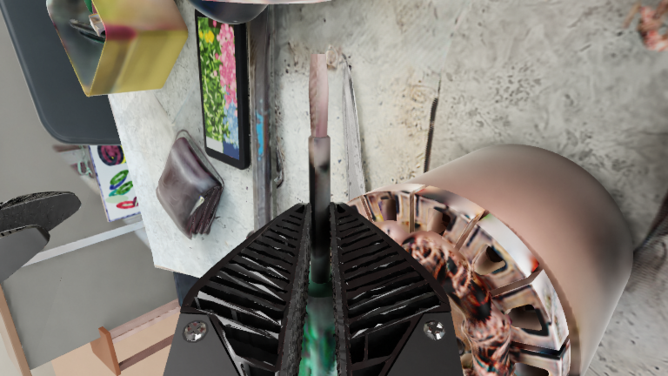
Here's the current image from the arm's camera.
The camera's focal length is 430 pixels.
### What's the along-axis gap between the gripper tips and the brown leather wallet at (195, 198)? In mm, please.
291 mm more.

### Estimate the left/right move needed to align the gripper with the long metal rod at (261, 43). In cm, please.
Best guess: 6.2 cm left.

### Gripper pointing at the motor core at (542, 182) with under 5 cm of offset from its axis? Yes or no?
no

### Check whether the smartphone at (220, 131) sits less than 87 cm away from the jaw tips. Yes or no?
yes

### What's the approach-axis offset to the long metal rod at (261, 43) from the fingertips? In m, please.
Something like 0.279 m.

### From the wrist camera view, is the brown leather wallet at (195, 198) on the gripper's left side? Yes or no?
yes

